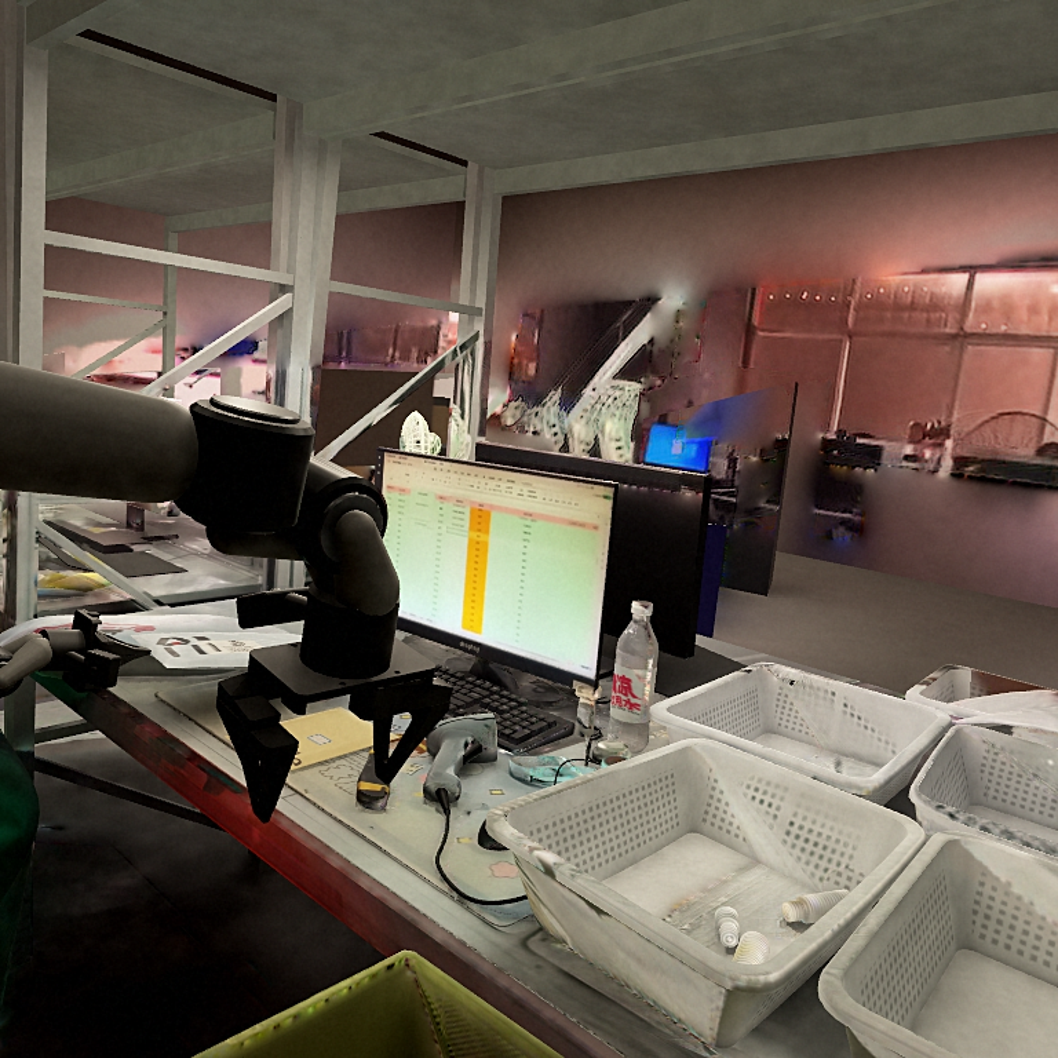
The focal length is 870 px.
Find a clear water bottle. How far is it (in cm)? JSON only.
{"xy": [645, 649], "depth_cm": 128.8}
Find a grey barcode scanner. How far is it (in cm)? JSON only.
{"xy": [453, 741], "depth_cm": 119.5}
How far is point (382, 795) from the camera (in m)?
1.076
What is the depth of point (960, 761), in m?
1.233
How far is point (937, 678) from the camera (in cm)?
148.4
